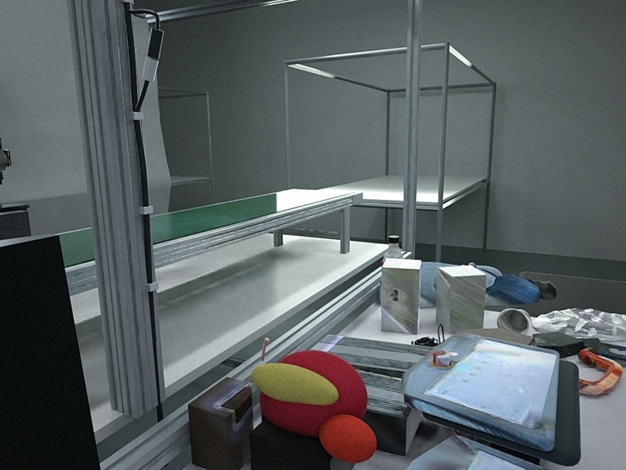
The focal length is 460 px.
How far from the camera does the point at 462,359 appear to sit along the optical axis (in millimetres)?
795

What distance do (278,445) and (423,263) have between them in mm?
908

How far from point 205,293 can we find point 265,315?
23.9 cm

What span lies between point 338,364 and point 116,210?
0.366 meters

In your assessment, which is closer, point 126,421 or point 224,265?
point 126,421

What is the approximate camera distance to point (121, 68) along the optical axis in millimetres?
599

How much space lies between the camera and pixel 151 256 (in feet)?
2.160

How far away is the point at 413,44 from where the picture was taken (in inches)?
62.67

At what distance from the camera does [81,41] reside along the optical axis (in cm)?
58.2

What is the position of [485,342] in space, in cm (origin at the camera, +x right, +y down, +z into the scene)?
(31.8, 19.9, 85.6)

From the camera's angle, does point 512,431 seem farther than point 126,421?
No

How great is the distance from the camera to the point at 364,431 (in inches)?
23.42

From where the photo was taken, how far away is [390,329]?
3.862 feet

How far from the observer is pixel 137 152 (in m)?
0.636

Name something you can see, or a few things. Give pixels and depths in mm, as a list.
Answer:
- blue cloth [515, 291]: 1358 mm
- orange handle [612, 370]: 923 mm
- carton [461, 309]: 1154 mm
- white box [399, 296]: 1154 mm
- brown box [210, 424]: 669 mm
- teach pendant [508, 383]: 712 mm

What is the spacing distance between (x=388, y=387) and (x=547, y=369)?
0.257 m

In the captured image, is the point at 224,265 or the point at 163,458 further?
the point at 224,265

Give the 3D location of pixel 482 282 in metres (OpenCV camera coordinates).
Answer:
(0.419, 0.117, 1.149)
